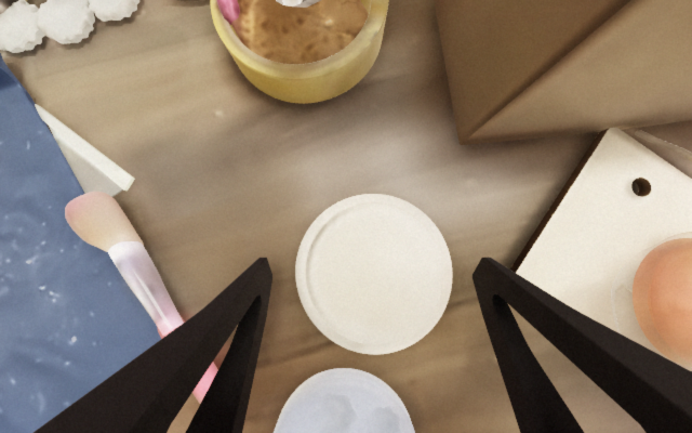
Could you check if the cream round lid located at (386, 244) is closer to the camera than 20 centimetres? yep
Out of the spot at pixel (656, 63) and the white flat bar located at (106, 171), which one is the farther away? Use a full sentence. As for the spot at pixel (656, 63) and the white flat bar located at (106, 171), the farther away is the white flat bar located at (106, 171).
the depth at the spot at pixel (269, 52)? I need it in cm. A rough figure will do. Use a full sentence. The distance between the camera and the spot at pixel (269, 52) comes out to 12 centimetres.
